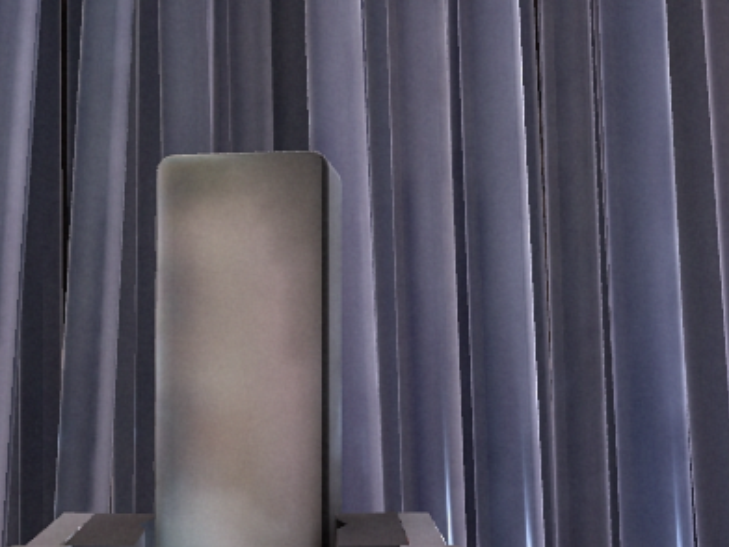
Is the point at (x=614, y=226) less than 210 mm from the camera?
yes
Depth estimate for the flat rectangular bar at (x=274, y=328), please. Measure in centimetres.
10.0 cm
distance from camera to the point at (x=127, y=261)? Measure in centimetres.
16.3 cm
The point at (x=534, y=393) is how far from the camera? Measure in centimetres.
11.4 cm
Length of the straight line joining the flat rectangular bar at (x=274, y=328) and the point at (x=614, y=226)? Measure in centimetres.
5.7 cm
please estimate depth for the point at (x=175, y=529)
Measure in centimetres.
10.0 cm
